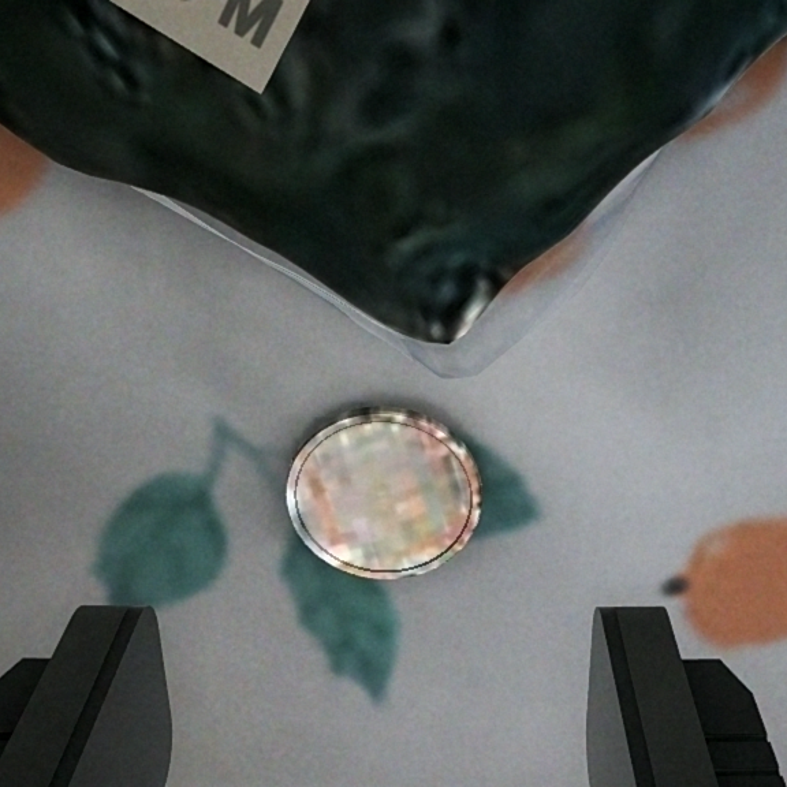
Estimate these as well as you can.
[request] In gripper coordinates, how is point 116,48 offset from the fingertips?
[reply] Estimate: 22 millimeters to the left, 62 millimeters up and 16 millimeters forward.
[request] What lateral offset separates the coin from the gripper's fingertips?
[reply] Looks like 4 millimeters to the right.
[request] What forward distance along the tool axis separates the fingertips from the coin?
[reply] The coin is 35 millimeters ahead.
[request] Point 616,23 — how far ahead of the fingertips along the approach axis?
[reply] Roughly 14 millimeters.
